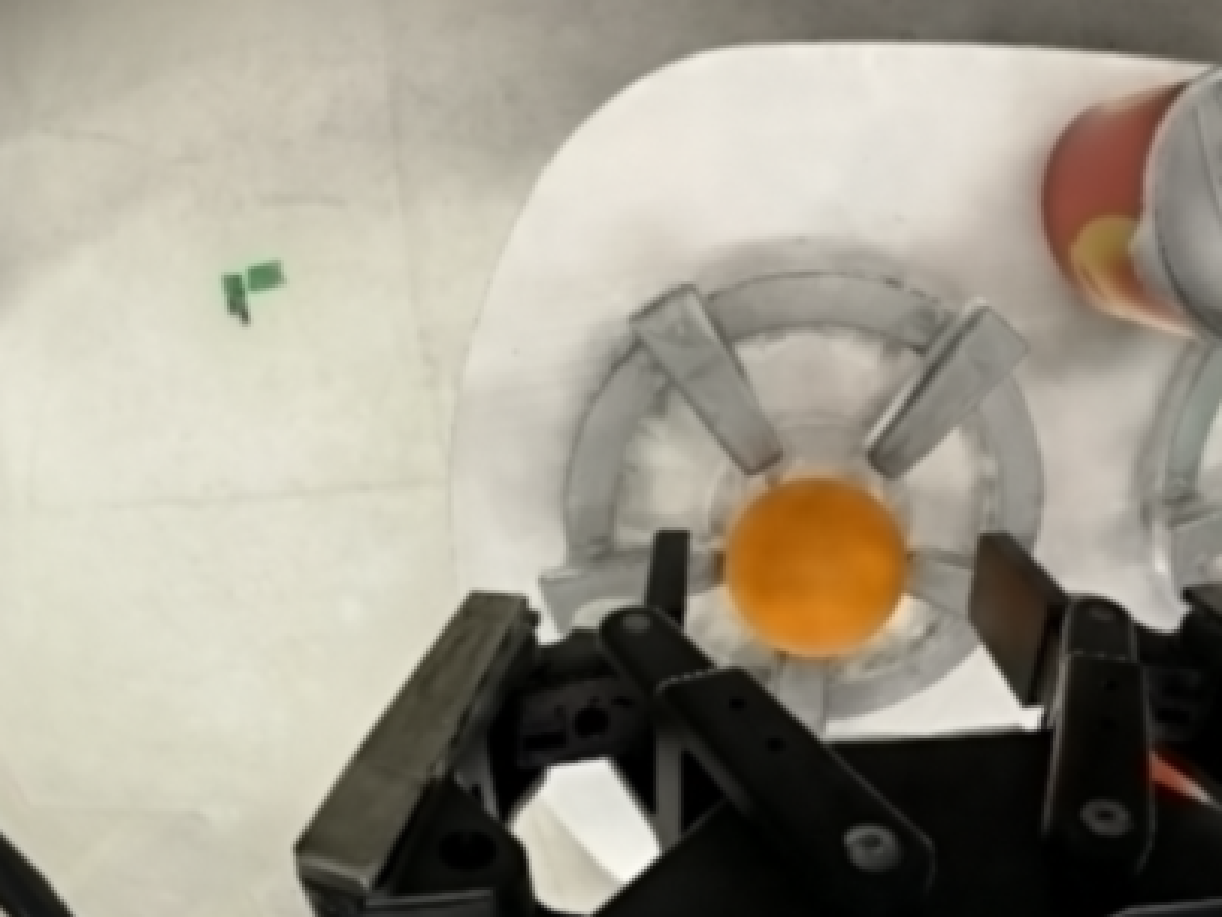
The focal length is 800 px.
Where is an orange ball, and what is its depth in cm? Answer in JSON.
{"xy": [851, 558], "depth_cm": 16.4}
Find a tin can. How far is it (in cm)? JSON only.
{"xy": [1081, 219], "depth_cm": 17.6}
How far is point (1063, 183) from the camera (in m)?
0.184
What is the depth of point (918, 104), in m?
0.193
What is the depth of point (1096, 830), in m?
0.066
